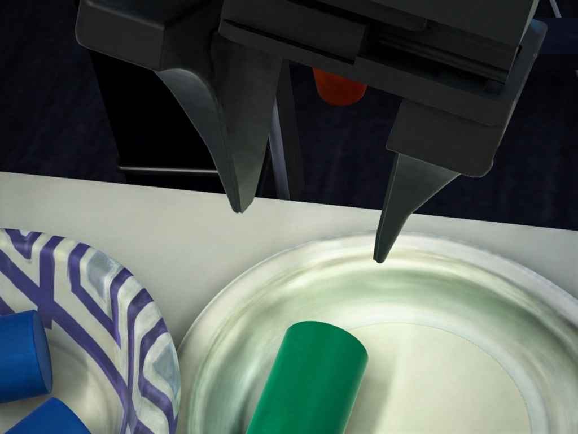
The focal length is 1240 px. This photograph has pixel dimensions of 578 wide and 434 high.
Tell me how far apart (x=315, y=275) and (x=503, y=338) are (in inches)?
2.70

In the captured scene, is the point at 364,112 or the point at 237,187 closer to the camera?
the point at 237,187

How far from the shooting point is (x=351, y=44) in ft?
0.793

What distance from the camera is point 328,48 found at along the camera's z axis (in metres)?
0.243

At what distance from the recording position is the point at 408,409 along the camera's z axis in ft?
1.344

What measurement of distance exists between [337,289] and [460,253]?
45 mm

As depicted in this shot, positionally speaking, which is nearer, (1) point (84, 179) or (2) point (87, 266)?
(2) point (87, 266)

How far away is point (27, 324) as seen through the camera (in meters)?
0.413

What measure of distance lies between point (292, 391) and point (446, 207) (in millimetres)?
1122

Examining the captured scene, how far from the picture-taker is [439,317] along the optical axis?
0.433 meters

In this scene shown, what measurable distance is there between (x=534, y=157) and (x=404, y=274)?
1.131 metres

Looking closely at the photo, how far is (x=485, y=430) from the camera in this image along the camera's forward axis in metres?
0.401

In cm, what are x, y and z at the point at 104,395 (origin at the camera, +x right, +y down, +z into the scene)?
(-6.3, 6.1, 42.0)

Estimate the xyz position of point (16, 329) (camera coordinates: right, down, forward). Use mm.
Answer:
(-91, 38, 412)

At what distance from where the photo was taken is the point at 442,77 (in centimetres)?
24.2

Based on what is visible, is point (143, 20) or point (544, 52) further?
point (544, 52)

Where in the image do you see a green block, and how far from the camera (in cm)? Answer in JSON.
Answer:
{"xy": [311, 394], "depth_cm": 38.8}

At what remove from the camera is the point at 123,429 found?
1.311 ft
